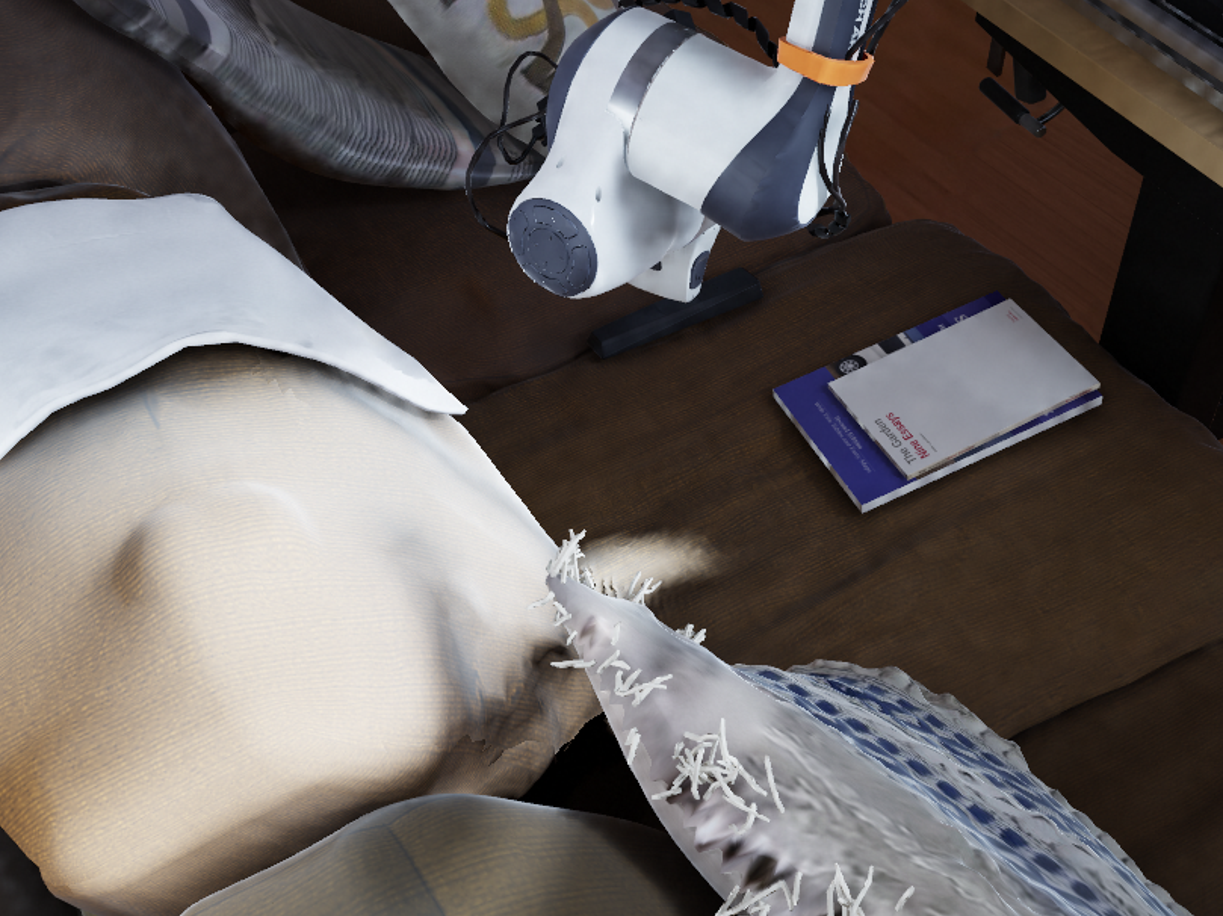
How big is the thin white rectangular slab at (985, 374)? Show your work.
Actual size ≈ 18.8 cm
Edges: (866, 432), (1055, 341)
Size in pixels = √((1055 − 866)² + (432 − 341)²) = 210 px
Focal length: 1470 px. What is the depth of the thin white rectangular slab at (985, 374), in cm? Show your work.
Depth = focal length × actual size / size in pixels = 1470 × 18.8 / 210 = 131.6 cm
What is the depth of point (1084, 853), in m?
0.806
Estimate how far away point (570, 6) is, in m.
1.393
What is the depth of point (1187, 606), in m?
1.127
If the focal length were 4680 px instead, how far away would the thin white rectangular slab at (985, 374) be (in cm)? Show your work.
Depth = focal length × actual size / size in pixels = 4680 × 18.8 / 210 = 419.0 cm
